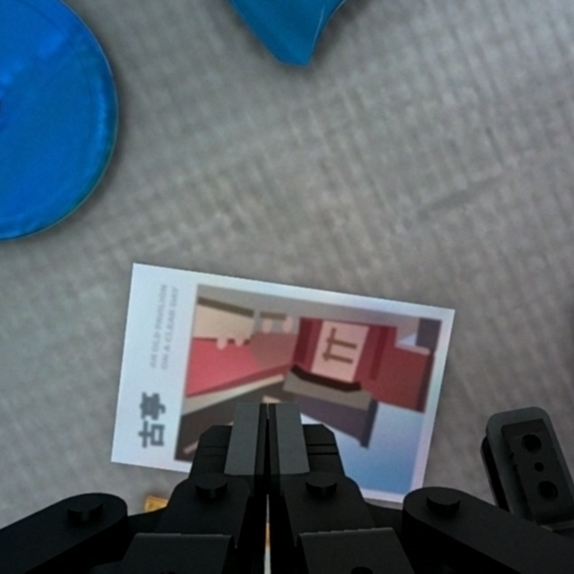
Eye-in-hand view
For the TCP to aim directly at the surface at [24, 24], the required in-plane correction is 98 millimetres to the left and 115 millimetres up.
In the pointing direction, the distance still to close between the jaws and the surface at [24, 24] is 156 millimetres.
